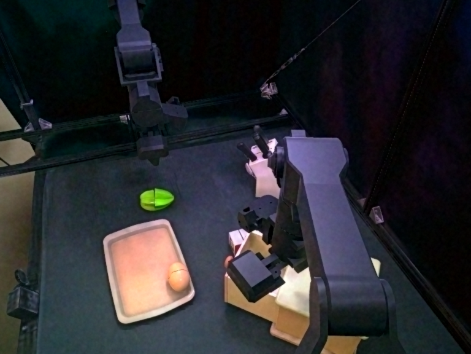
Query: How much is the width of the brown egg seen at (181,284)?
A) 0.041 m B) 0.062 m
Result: A) 0.041 m
